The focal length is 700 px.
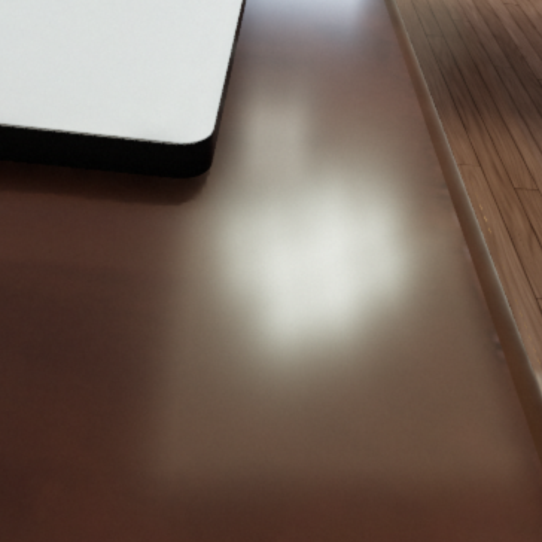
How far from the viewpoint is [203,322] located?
0.09 m

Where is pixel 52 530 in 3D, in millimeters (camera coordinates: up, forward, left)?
(-25, 73, 21)

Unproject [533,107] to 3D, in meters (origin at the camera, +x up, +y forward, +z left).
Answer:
(0.426, 1.730, -0.689)

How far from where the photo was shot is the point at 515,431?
85 millimetres

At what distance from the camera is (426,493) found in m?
0.08

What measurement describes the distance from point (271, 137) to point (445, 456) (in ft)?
0.22

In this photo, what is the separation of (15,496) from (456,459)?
0.154 feet

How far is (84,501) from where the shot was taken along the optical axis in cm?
7.5

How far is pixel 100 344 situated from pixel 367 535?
39mm

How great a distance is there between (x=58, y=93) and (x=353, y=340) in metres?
0.07

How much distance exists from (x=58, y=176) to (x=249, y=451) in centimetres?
5.7

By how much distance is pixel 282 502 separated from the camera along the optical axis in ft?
0.25

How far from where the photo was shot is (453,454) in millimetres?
82

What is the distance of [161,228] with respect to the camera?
4.18 inches

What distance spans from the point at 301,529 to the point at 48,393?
1.27 inches

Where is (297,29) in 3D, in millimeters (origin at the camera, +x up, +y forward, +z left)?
(58, 163, -6)

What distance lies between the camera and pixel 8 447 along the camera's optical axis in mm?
79

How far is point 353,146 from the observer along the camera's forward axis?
0.418 feet
